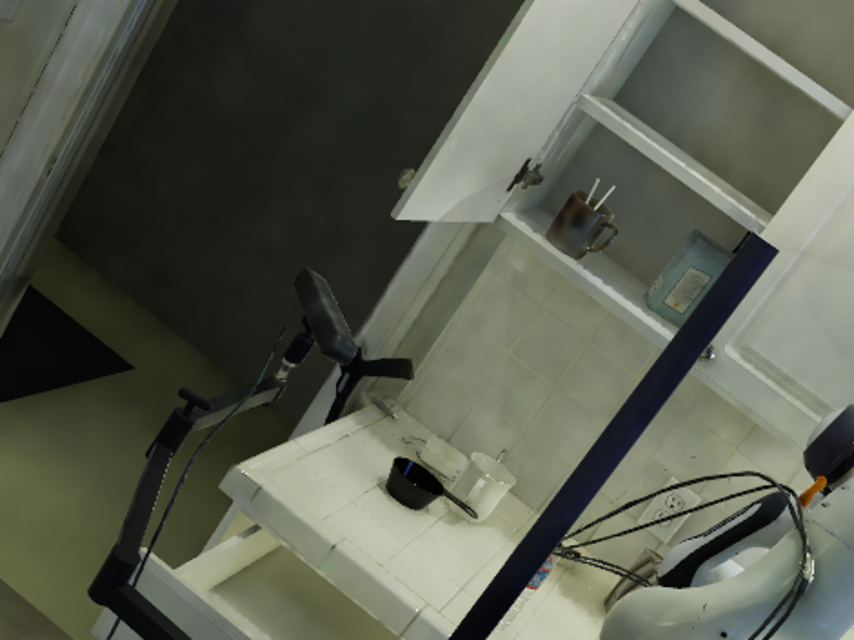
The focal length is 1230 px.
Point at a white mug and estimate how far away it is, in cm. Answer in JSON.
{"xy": [495, 482], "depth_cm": 209.3}
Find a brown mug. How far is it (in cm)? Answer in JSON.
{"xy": [576, 240], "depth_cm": 200.7}
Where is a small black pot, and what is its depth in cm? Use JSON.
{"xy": [418, 491], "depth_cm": 202.4}
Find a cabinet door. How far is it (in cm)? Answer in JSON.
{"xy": [544, 46], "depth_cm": 165.8}
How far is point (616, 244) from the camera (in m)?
2.227
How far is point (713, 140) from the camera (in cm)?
214.5
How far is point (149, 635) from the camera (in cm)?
103.3
